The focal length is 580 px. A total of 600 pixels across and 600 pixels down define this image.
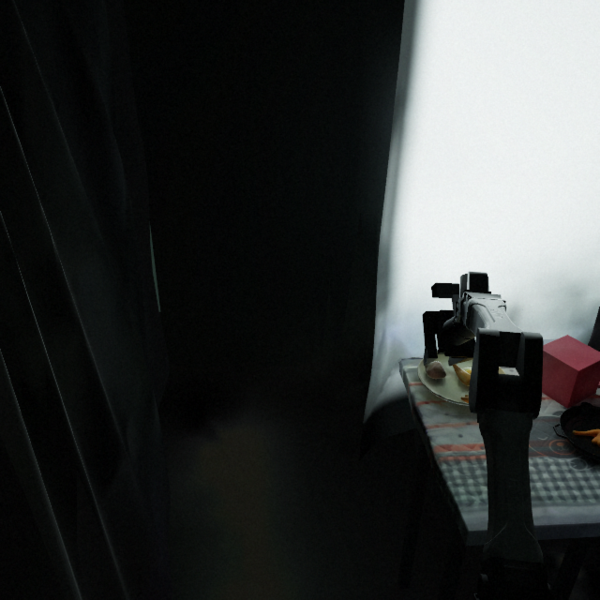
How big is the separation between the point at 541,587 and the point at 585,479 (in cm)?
42.5

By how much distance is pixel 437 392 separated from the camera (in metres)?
1.257

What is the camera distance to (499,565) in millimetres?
714

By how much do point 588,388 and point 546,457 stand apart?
23.4cm

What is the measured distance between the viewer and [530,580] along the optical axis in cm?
70.6

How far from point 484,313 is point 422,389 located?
368mm

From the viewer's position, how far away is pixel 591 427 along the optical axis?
46.24 inches

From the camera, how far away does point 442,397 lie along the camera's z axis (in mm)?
1212

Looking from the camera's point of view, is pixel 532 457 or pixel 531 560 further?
pixel 532 457

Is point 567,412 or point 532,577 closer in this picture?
point 532,577

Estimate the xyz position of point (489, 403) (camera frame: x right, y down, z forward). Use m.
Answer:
(0.268, 0.146, 0.819)

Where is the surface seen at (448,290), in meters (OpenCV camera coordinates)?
(0.310, -0.021, 1.210)

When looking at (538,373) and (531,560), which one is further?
(538,373)

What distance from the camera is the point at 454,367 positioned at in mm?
1318

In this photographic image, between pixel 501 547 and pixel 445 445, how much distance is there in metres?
0.401

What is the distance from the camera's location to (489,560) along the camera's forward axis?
725 mm

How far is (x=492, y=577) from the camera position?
0.707m

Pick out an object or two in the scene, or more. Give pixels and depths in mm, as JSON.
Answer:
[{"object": "black frying pan", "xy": [584, 421], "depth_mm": 1189}]
